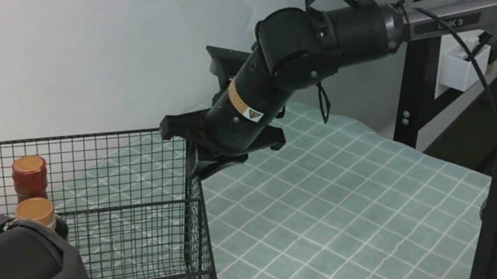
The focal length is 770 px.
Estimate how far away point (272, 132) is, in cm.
85.3
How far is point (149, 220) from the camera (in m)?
1.116
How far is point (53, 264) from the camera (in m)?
0.448
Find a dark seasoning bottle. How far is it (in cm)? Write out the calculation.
Pixel: (34, 170)
Edges: (13, 181), (46, 176)
Size in the image = √((46 - 13)² + (181 - 176)²) = 33 px
Physical size ≈ 3.1 cm
Depth = focal length · physical size / size in the image = 770 · 3.1 / 33 = 72.3 cm
